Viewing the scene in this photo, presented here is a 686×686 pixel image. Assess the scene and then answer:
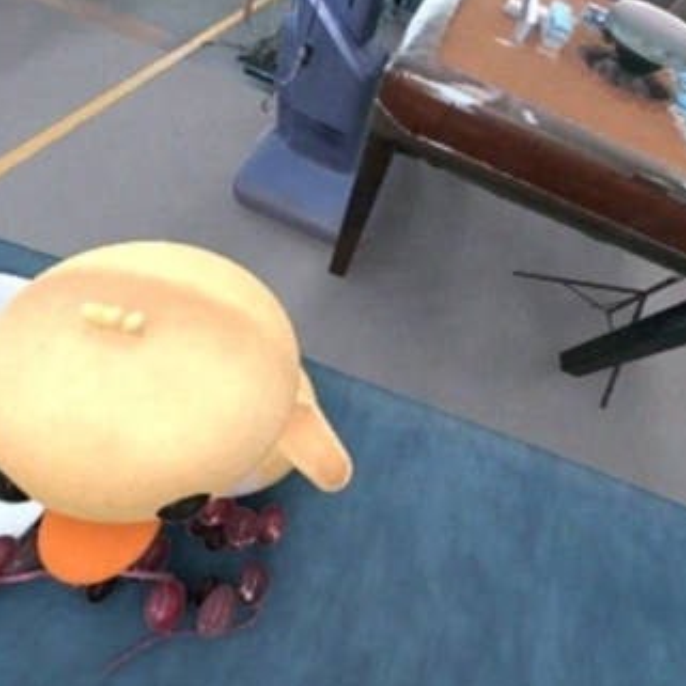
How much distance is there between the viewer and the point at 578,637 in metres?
0.263

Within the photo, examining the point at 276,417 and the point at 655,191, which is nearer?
the point at 276,417

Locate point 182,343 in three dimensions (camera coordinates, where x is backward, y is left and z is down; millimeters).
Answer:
(-79, 35, -2)

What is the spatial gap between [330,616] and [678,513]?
0.306 m

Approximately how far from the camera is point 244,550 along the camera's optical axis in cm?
24.4

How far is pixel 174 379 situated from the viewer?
77mm

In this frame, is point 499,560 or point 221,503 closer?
point 221,503

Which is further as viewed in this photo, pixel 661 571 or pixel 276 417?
pixel 661 571

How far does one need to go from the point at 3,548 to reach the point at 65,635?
2.40 inches

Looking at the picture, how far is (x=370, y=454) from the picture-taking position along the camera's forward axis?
0.274 meters

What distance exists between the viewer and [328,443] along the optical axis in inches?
6.72

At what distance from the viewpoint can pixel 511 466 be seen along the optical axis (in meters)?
0.290

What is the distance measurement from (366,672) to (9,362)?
0.856 ft

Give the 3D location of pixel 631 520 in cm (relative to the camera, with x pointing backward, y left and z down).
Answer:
(-29.4, -24.3, 13.9)

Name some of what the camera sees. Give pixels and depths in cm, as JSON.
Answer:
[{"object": "yellow plush toy", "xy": [120, 381], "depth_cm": 7.4}]

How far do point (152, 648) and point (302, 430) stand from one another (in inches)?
6.37

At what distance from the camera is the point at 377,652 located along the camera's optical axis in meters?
0.241

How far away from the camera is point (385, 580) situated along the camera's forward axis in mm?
252
